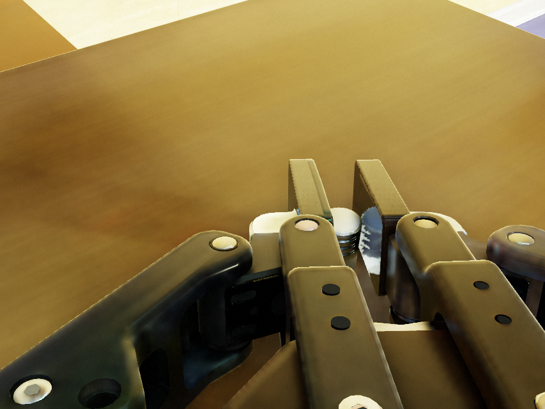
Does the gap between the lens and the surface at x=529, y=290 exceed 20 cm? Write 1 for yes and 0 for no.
0
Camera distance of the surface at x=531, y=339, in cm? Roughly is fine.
9
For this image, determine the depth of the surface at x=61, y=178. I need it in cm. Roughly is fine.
20
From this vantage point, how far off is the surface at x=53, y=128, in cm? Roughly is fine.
22
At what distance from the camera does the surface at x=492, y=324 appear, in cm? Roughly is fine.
9
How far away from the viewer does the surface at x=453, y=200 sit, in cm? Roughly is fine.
19
